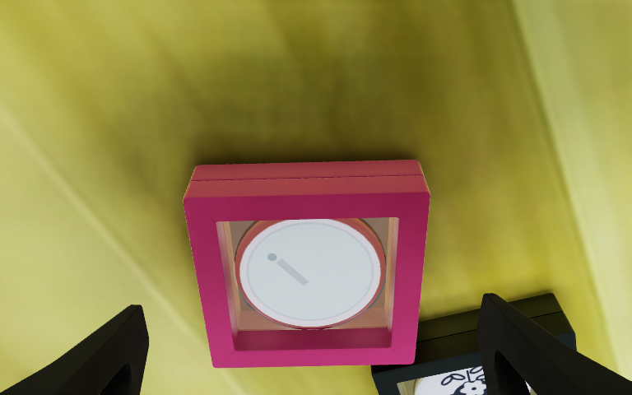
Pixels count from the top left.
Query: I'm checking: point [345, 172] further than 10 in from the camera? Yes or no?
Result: No.
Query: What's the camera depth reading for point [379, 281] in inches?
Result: 6.8 in.
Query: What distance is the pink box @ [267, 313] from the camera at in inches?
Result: 7.1 in.
